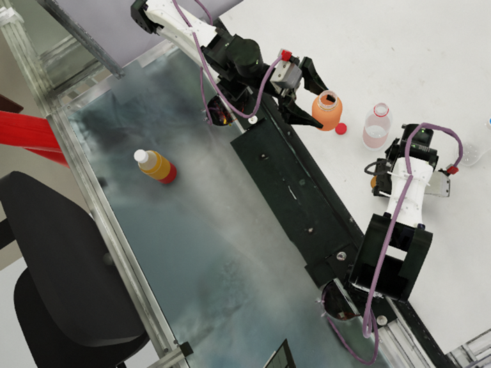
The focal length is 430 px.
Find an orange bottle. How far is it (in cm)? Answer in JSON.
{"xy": [333, 112], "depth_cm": 87.4}
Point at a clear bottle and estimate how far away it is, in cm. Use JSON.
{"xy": [373, 141], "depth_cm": 103.6}
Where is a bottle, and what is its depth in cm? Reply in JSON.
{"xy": [153, 166], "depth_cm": 108.2}
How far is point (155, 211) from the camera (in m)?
1.202
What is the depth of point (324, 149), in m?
1.154
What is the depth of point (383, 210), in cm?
109.0
